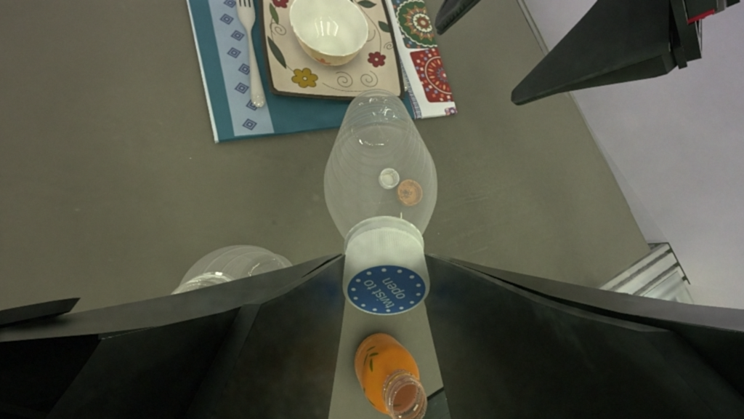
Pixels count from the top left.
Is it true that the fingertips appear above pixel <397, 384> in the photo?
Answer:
Yes.
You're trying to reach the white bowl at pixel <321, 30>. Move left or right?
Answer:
left
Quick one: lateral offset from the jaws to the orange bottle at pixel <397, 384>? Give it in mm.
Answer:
Just about 19 mm to the right.
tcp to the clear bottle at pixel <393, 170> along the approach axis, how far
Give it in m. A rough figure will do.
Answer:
Close to 0.03 m.
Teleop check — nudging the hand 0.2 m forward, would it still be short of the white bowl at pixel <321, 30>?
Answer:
yes
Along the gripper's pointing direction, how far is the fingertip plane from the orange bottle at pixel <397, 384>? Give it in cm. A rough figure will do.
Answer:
2 cm more.
